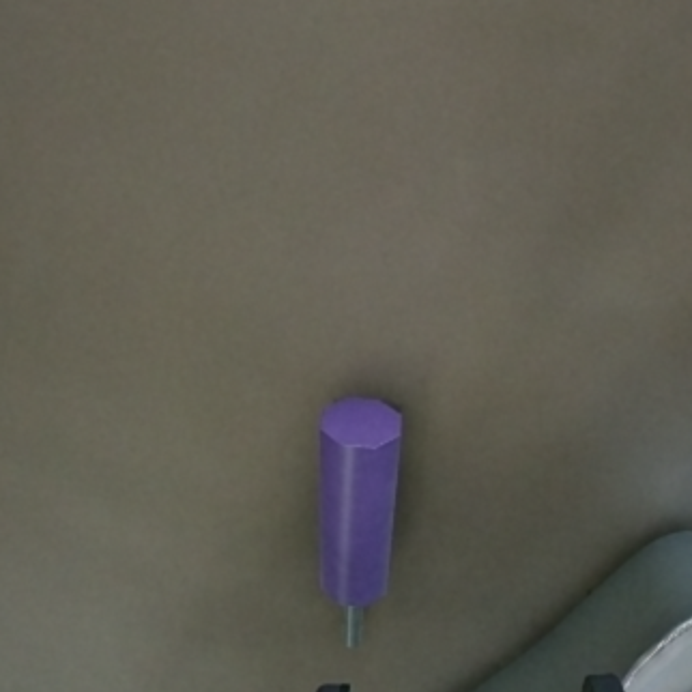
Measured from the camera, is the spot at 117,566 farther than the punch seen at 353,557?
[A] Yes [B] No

A

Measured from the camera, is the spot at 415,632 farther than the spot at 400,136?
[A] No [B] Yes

B

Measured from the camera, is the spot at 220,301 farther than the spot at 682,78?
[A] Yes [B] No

A

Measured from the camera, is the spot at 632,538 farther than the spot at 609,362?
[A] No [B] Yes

B

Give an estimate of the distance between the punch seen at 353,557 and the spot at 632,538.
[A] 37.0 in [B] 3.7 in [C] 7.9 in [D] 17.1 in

B

